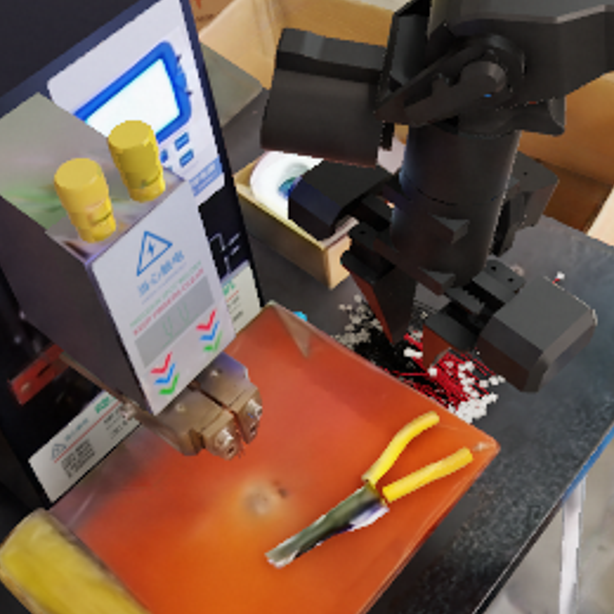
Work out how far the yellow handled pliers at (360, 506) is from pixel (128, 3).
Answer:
Roughly 0.332 m.
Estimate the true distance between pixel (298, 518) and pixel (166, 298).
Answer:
Roughly 0.198 m.
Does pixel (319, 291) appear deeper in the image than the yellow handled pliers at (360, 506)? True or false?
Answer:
True.
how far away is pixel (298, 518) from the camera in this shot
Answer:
Roughly 0.744 m.
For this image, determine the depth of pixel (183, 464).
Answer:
Roughly 0.780 m.
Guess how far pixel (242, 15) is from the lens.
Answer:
Roughly 1.785 m.
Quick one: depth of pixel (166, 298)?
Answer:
Roughly 0.615 m.
